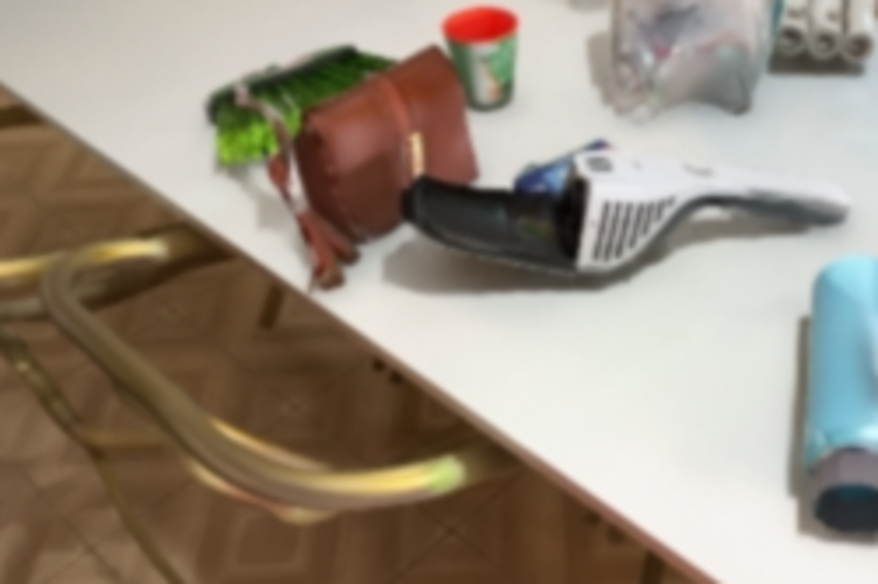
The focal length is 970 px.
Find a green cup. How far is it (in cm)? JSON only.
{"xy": [491, 71], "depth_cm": 109.6}
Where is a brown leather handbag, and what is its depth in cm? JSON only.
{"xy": [365, 138], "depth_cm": 93.0}
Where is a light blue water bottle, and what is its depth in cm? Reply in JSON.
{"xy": [869, 305], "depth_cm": 75.2}
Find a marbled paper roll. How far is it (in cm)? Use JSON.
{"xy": [830, 22], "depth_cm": 110.8}
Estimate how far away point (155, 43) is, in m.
1.322
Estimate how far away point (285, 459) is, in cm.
103.9
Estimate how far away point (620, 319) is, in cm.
86.8
